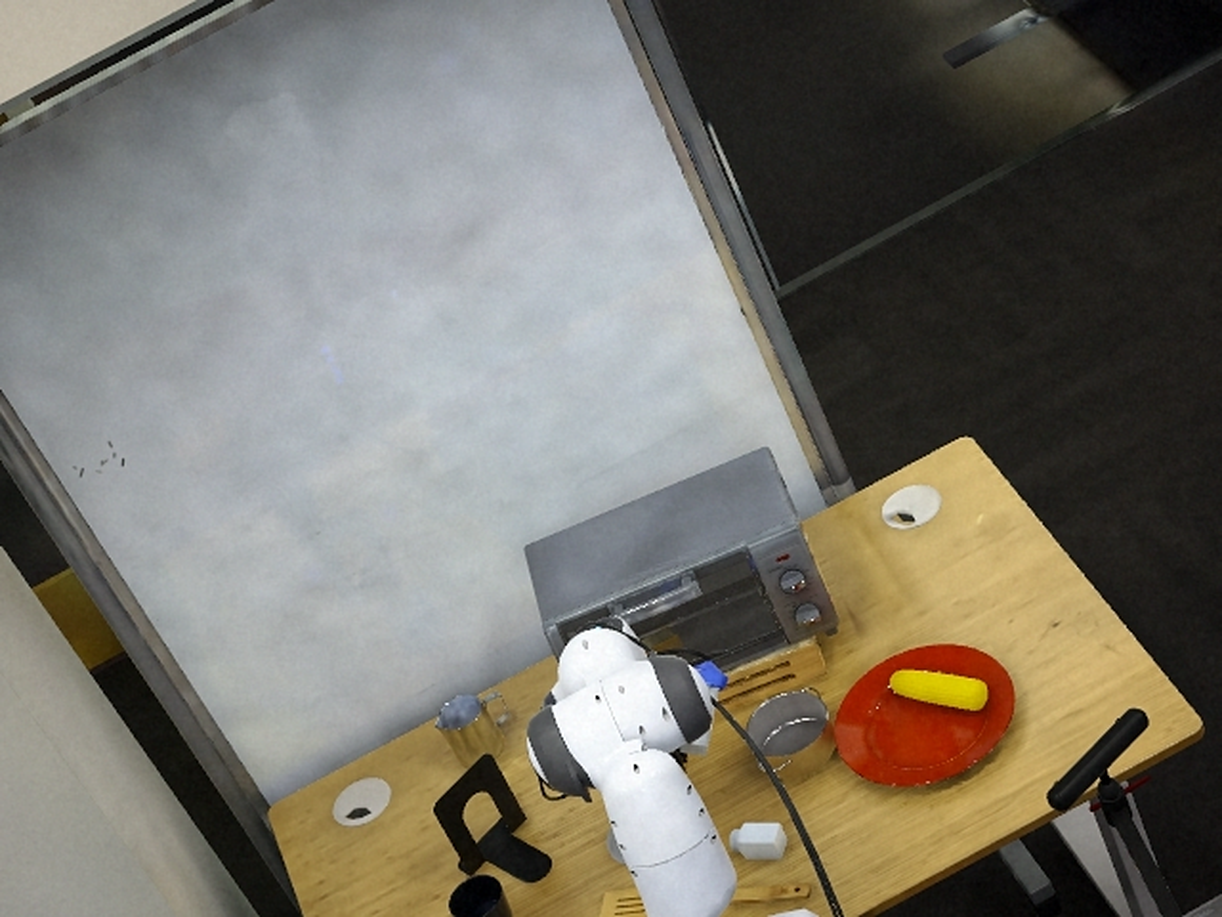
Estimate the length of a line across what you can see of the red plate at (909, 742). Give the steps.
Physical size ≈ 25.5 cm
Opposite edges: (842, 756), (1007, 674)
Size in pixels = √((1007 - 842)² + (756 - 674)²) = 184 px
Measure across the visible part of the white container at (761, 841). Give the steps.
Physical size ≈ 7.7 cm
Opposite edges: (729, 841), (786, 841)
Size in pixels = 786 - 729 = 57 px
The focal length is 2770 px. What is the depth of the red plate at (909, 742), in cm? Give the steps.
Distance = focal length · physical size / size in pixels = 2770 · 25.5 / 184 = 383.9 cm
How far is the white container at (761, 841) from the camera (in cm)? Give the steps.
Distance = focal length · physical size / size in pixels = 2770 · 7.7 / 57 = 374.2 cm
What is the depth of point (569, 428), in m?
4.084
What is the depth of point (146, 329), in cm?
378.1
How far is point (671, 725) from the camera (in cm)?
316.9
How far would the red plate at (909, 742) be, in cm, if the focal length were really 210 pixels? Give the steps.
Distance = focal length · physical size / size in pixels = 210 · 25.5 / 184 = 29.1 cm
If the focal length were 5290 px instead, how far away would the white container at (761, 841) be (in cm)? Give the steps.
Distance = focal length · physical size / size in pixels = 5290 · 7.7 / 57 = 714.6 cm
